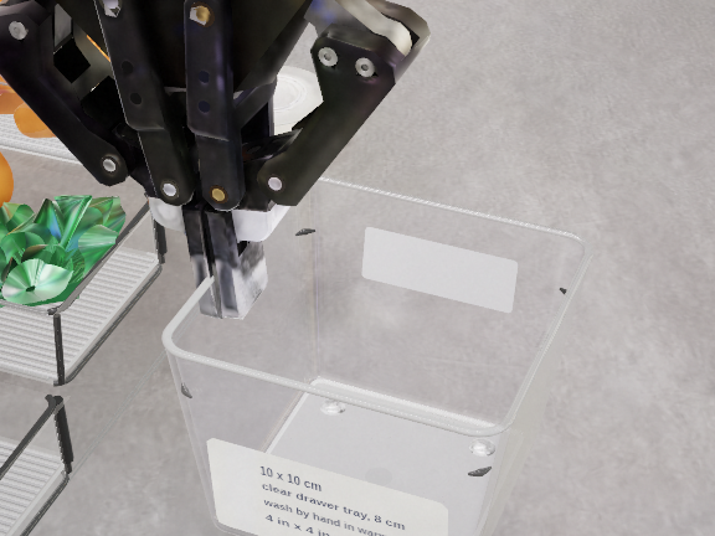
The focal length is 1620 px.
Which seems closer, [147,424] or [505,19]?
[147,424]

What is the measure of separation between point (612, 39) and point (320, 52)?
426mm

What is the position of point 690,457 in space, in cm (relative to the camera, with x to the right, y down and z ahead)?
(11.5, 6.5, 56.1)

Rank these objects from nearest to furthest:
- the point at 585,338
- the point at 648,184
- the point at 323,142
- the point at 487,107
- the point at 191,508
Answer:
the point at 323,142 → the point at 191,508 → the point at 585,338 → the point at 648,184 → the point at 487,107

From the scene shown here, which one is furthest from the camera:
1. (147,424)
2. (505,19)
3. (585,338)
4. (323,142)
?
(505,19)

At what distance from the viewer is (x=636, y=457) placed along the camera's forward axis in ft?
1.84

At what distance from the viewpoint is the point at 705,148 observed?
0.72m

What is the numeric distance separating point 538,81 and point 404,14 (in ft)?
1.19

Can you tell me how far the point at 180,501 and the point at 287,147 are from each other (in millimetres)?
166

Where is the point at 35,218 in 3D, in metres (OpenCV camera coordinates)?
(-0.111, -0.017, 0.554)

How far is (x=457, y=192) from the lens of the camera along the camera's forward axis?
0.69 m

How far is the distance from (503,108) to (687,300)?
0.16 metres

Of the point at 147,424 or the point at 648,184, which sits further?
the point at 648,184

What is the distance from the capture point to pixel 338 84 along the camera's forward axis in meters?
0.41

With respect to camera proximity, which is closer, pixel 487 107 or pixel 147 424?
pixel 147 424

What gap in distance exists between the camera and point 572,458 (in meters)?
0.56

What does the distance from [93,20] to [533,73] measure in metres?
0.38

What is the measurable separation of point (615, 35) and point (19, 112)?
1.131ft

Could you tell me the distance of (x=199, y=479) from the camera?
1.820 ft

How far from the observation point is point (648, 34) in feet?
2.66

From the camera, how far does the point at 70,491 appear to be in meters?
0.55

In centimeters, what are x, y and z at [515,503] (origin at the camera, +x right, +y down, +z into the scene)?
(5.3, 7.9, 54.4)

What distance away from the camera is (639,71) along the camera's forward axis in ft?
2.56
